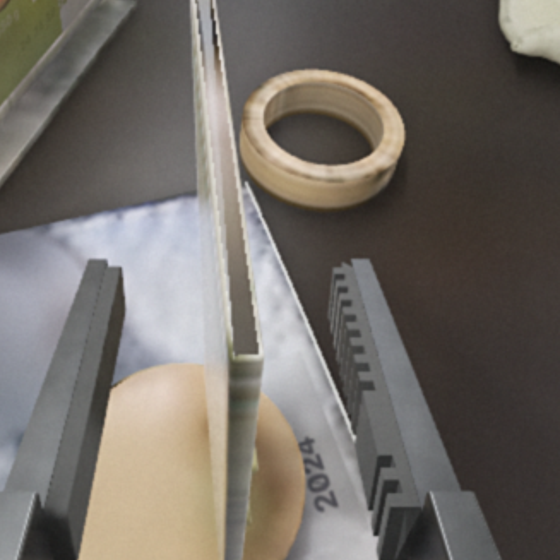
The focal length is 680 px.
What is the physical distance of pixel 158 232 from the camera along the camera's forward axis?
382 millimetres

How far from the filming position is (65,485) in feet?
0.293

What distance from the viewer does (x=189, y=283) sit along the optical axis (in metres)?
0.364

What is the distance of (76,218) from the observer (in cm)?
38.3

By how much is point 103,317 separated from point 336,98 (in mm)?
370

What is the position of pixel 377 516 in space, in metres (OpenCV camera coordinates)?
(0.013, 0.032, 0.098)

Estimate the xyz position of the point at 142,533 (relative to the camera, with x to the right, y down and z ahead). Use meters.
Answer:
(-0.054, 0.098, 0.271)

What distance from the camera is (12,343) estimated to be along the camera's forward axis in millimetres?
336

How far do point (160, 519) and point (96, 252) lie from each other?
0.155m

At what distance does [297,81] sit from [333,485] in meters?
0.258

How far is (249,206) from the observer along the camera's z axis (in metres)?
0.397

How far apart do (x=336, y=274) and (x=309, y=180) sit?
0.273 meters

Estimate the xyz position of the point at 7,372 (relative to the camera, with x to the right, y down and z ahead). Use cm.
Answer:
(-13.3, 4.5, 32.7)

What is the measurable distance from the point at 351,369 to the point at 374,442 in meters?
0.018

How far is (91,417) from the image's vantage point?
0.101 metres

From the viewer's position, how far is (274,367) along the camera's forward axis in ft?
1.118

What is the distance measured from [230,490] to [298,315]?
22.1cm

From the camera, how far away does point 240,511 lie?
5.91 inches
